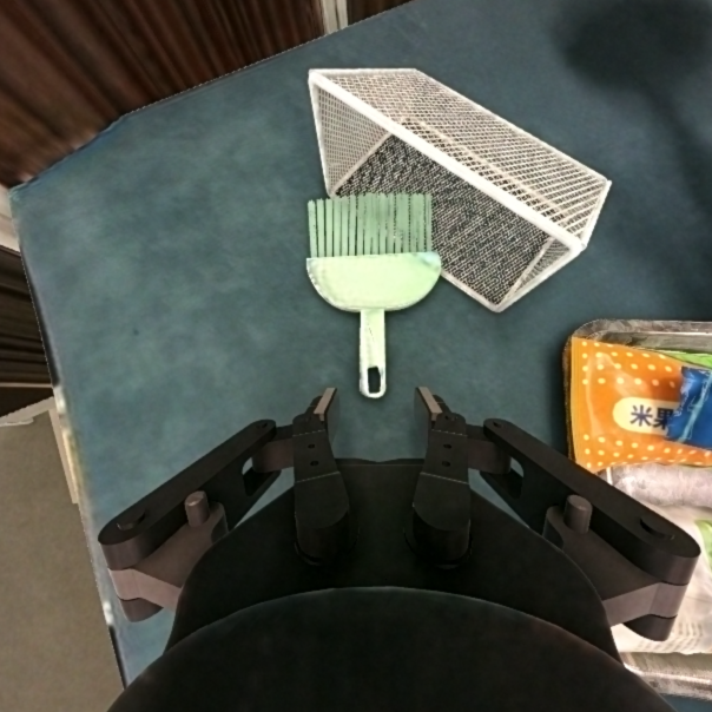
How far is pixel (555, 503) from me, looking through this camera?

71 millimetres.

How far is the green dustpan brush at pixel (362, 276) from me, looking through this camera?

214 millimetres.

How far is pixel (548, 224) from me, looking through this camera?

123 millimetres.

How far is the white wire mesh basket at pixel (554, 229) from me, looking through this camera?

123 millimetres.

